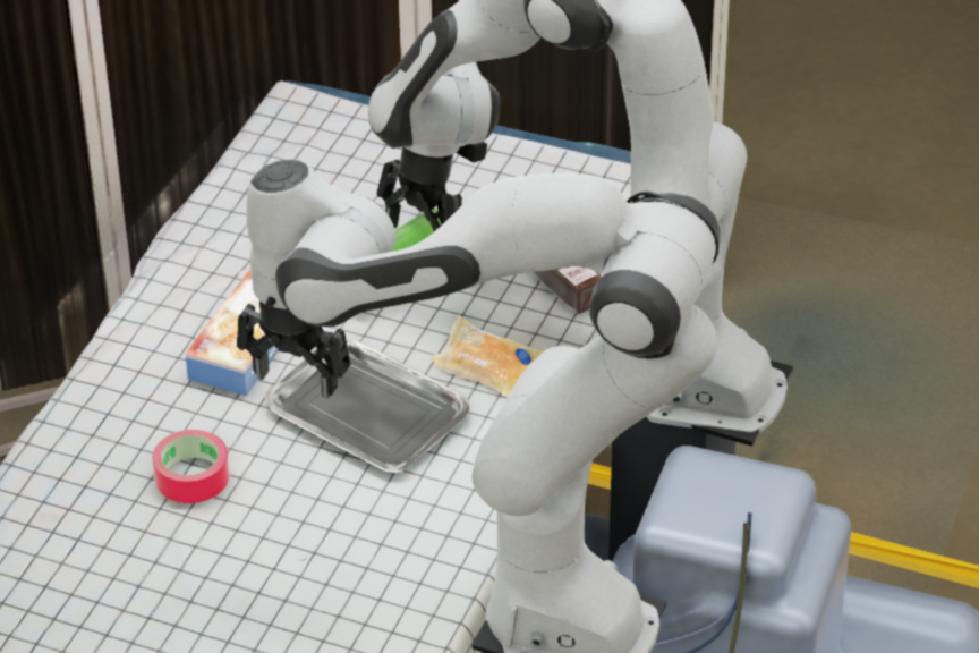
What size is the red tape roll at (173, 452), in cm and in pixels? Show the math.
Actual span ≈ 10.2 cm
Edge pixels: (154, 471), (228, 461)
Span in the image = √((228 - 154)² + (471 - 461)²) = 75 px
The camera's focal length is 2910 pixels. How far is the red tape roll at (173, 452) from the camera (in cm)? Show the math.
Distance from the camera = focal length × actual span / span in the image = 2910 × 10.2 / 75 = 395.8 cm
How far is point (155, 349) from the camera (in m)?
4.192
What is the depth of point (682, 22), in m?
3.703
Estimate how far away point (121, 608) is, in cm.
381.8
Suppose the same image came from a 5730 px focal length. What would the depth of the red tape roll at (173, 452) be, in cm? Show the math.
Distance from the camera = focal length × actual span / span in the image = 5730 × 10.2 / 75 = 779.3 cm
